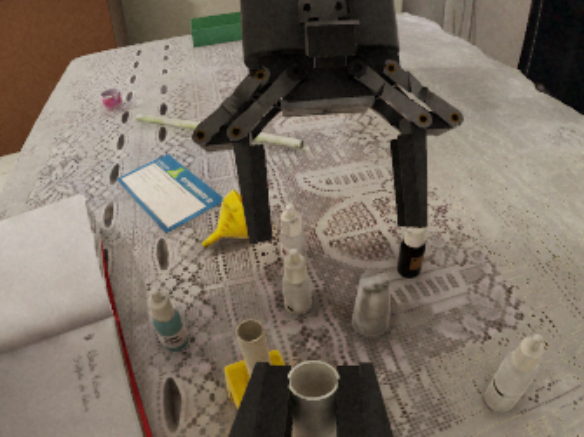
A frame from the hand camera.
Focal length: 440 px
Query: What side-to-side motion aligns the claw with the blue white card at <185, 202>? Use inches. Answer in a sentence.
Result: For the fingers to line up with the blue white card at <185, 202>, the hand should shift 6in left.
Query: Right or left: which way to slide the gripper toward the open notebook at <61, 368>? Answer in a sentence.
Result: Horizontally, the open notebook at <61, 368> is offset from the gripper to the left.
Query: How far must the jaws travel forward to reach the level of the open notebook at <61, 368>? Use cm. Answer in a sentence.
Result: The forward offset of the open notebook at <61, 368> from the gripper's fingertips along the gripper's axis is 13cm.
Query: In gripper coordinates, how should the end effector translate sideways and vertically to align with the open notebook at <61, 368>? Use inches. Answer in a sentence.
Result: Aligning the claw with the open notebook at <61, 368> in the gripper frame takes 8in left and 5in down.
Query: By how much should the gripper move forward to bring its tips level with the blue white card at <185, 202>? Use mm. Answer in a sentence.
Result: The forward distance from the fingertips along the gripper's axis to the blue white card at <185, 202> is 348mm.
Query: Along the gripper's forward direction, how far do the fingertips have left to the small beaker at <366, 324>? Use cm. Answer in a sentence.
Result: Only counting the approach direction, the small beaker at <366, 324> is forward of the fingertip plane by 18cm.
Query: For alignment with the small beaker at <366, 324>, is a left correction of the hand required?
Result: no
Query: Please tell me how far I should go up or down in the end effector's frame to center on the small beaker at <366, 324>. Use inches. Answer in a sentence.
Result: In gripper coordinates, the vertical correction needed to align with the small beaker at <366, 324> is 4in down.
